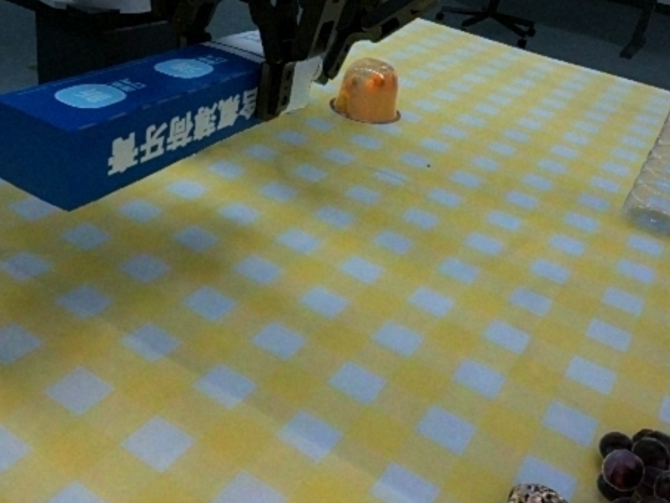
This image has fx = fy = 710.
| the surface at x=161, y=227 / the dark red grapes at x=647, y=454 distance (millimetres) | 345 |
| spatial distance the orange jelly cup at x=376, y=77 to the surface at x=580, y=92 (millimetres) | 394 |
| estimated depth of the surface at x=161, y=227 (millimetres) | 521 |
